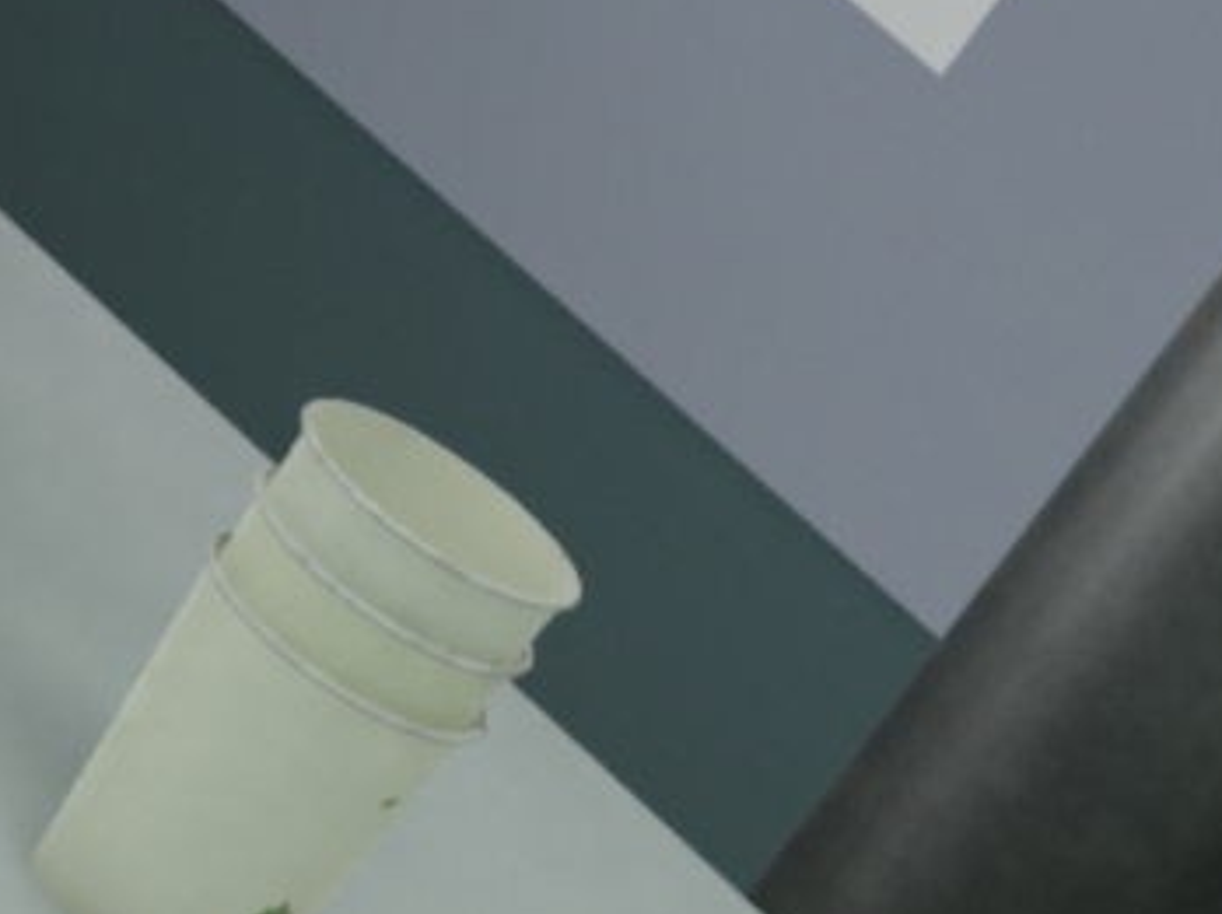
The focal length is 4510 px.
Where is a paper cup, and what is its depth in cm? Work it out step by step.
Location: (208, 821)
Edge pixels: (123, 710), (353, 869)
Span in pixels = √((353 − 123)² + (869 − 710)²) = 280 px
Real span ≈ 6.2 cm
Depth = focal length × real span ÷ span in pixels = 4510 × 6.2 ÷ 280 = 99.9 cm
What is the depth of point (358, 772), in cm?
100.1
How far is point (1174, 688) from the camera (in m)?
1.410
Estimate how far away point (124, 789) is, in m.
1.008
